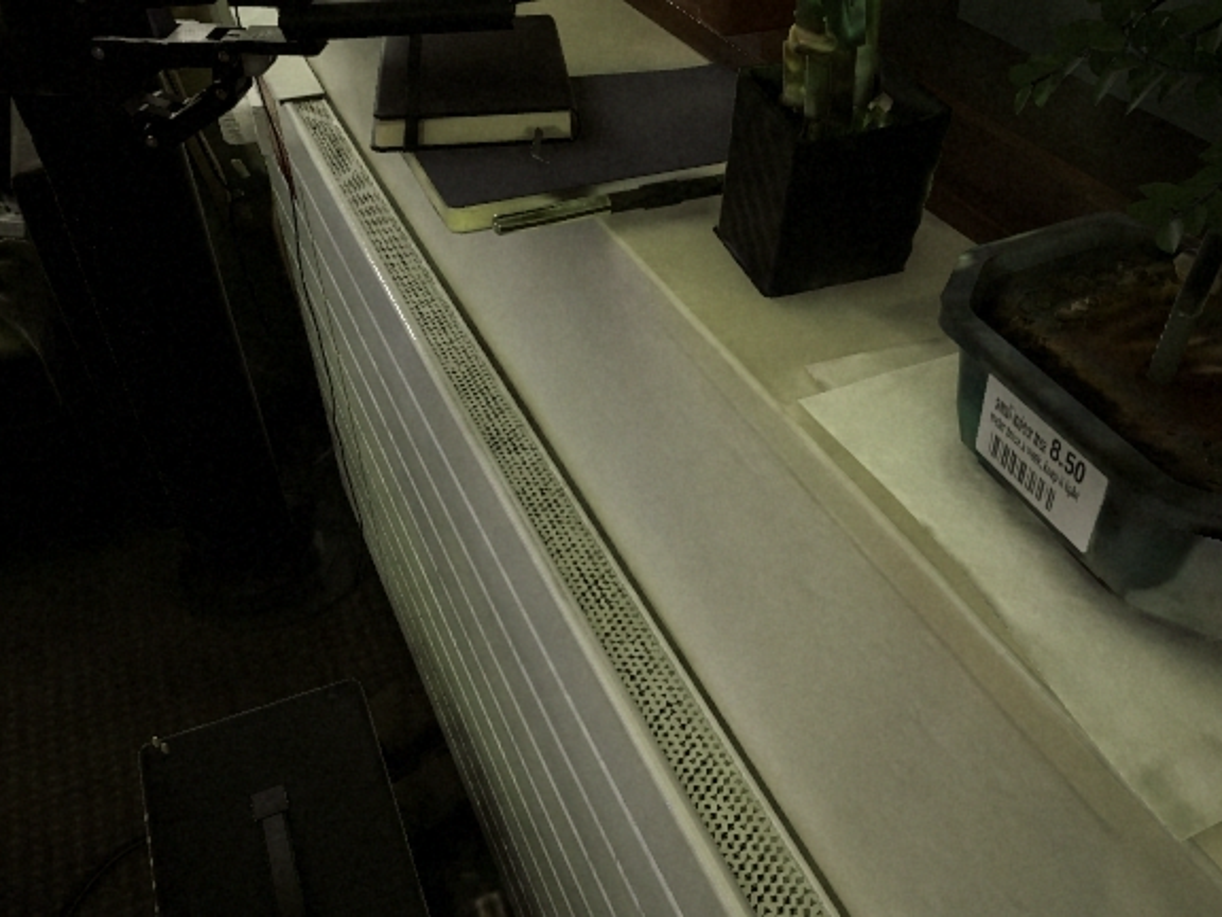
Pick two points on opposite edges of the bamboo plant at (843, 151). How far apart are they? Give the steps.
Physical size: about 8.4 cm
Edge pixels: (730, 134), (937, 166)
Size in pixels = sqrt((937 - 730)^2 + (166 - 134)^2) = 209 px
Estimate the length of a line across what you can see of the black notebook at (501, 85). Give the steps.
Physical size: about 9.4 cm
Edge pixels: (378, 80), (572, 88)
Size in pixels = sqrt((572 - 378)^2 + (88 - 80)^2) = 194 px
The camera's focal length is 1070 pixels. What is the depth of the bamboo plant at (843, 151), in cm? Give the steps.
Distance = focal length * physical size / size in pixels = 1070 * 8.4 / 209 = 43.0 cm
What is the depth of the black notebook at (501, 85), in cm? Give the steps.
Distance = focal length * physical size / size in pixels = 1070 * 9.4 / 194 = 51.8 cm
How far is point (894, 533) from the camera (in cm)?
32.1
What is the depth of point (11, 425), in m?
1.60
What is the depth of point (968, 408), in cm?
32.5
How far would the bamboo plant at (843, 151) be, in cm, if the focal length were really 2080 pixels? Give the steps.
Distance = focal length * physical size / size in pixels = 2080 * 8.4 / 209 = 83.6 cm
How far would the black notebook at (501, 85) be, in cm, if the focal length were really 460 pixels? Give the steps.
Distance = focal length * physical size / size in pixels = 460 * 9.4 / 194 = 22.3 cm
